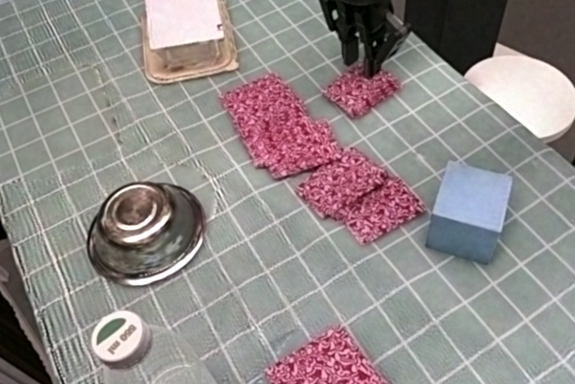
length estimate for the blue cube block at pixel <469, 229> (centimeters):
10
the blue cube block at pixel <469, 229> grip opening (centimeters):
7
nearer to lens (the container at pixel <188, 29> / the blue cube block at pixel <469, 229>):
blue cube block
